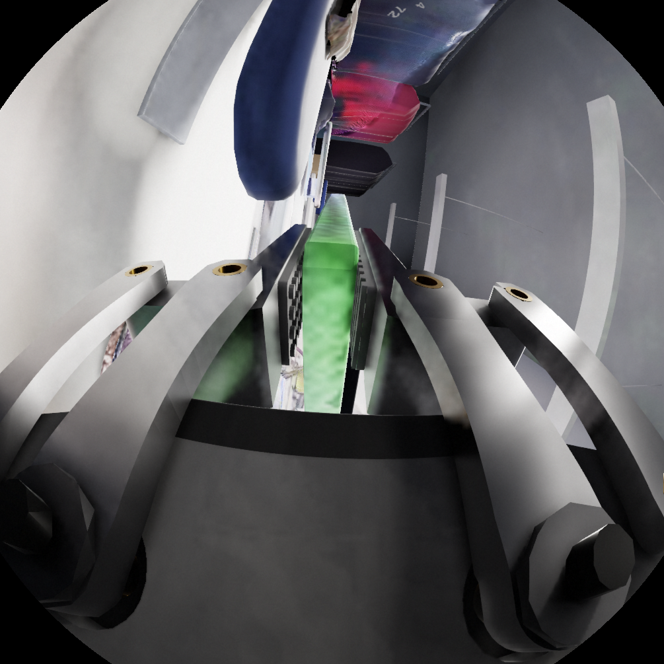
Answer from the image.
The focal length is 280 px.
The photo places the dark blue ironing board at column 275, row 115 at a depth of 13.0 cm.
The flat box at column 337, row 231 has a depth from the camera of 8.0 cm.
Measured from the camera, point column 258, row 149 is 14.6 cm away.
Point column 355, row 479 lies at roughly 2.0 cm from the camera.
